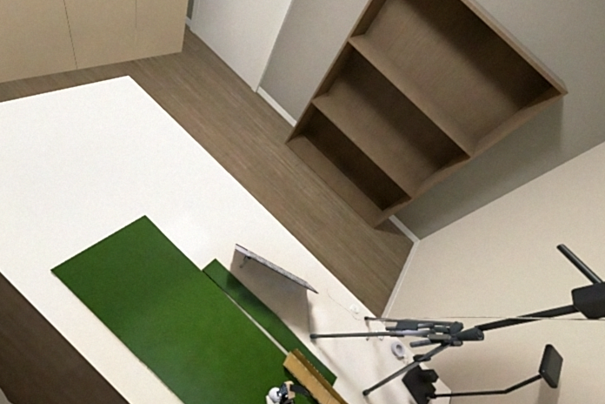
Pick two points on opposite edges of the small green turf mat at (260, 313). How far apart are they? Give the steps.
Real size ≈ 62.1 cm
Edges: (208, 263), (334, 383)
Apparent size = sqrt((334 - 208)^2 + (383 - 263)^2) = 174 px
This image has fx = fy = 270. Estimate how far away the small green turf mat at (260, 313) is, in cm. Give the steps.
Distance from the camera = focal length * real size / apparent size = 270 * 62.1 / 174 = 96.4 cm
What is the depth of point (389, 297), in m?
2.287
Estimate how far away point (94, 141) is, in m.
1.001
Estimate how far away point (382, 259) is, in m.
2.466
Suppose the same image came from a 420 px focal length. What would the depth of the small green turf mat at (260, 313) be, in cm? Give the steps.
Distance from the camera = focal length * real size / apparent size = 420 * 62.1 / 174 = 149.9 cm
